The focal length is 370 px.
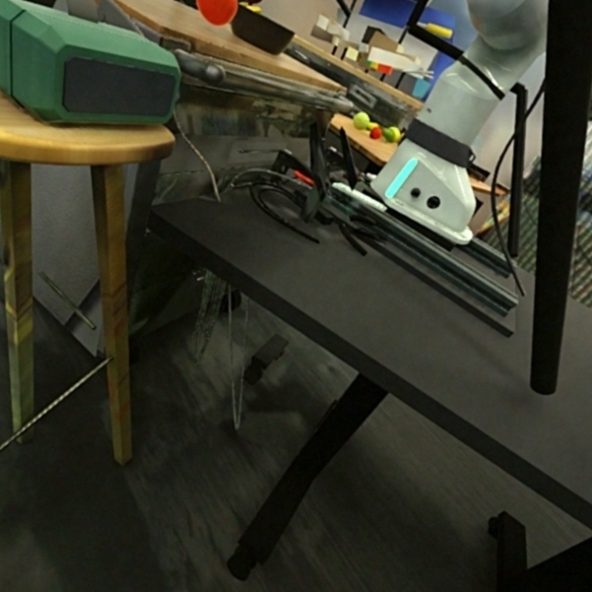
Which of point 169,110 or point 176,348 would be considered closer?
point 169,110

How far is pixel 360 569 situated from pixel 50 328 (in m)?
1.081

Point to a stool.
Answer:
[110,145]

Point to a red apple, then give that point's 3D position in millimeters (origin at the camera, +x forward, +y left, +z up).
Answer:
(218, 12), at (742, 154, 562)

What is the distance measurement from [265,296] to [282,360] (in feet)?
3.332

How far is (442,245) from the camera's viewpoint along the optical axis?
0.664 metres

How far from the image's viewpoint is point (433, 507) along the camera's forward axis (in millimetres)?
1172

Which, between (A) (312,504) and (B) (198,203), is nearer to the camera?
(B) (198,203)

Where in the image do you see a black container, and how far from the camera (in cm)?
[269,33], 88.7 cm

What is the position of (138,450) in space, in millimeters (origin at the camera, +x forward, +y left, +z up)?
(945, 397, -389)

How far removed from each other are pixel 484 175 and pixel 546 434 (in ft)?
6.316

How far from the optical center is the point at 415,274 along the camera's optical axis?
2.026ft

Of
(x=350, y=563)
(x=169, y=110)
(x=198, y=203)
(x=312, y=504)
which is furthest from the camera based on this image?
(x=312, y=504)

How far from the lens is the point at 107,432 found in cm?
94.8

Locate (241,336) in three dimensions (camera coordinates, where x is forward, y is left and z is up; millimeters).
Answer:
(1416, 205, -152)

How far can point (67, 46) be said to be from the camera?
30.7 centimetres

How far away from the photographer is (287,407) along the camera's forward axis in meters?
1.243

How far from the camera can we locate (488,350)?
520 millimetres

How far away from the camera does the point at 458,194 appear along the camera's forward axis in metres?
0.655

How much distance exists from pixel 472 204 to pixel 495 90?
0.180 metres
